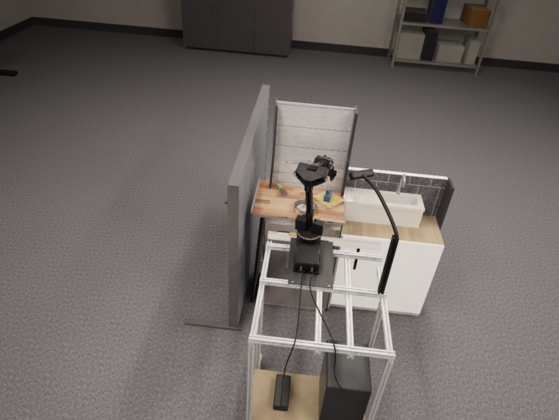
* **deeper of the point at (456,268) and the point at (345,403):** the point at (456,268)
* **sensor-to-point at (475,181) distance:** 11.3 feet
* **the point at (34,241) depth (from camera):** 8.5 feet
* **closest between the point at (222,195) and the point at (2,383):** the point at (2,383)
* **range to the point at (2,412):** 5.9 feet
